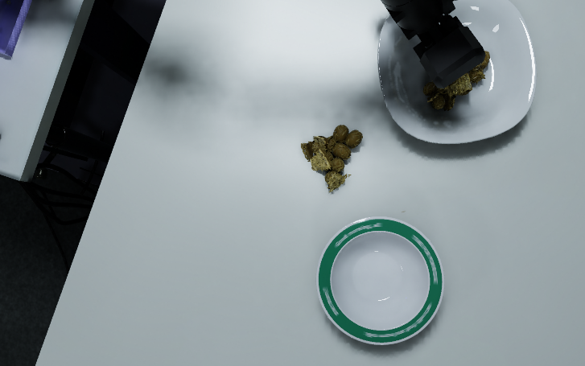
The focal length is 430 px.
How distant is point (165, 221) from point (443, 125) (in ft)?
1.395

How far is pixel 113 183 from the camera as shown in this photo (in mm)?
652

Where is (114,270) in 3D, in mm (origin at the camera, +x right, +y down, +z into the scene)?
(-265, 132, 638)

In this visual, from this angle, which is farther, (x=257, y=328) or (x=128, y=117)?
(x=128, y=117)

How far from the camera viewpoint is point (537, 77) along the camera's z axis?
60.3cm

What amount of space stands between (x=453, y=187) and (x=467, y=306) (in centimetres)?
16.8

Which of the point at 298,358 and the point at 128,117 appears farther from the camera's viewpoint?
the point at 128,117

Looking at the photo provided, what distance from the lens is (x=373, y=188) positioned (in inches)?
24.06

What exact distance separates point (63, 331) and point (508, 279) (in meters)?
0.651

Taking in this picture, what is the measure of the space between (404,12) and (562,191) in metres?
0.343

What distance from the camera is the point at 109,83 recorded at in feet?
3.737

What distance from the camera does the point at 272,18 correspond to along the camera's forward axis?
652 mm

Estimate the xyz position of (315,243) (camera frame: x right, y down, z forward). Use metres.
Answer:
(0.033, 0.088, 0.612)

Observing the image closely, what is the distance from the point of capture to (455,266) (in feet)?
1.930

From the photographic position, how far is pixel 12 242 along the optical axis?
144.2cm

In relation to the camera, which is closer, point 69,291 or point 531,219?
point 531,219

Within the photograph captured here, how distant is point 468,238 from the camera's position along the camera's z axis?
1.937 feet
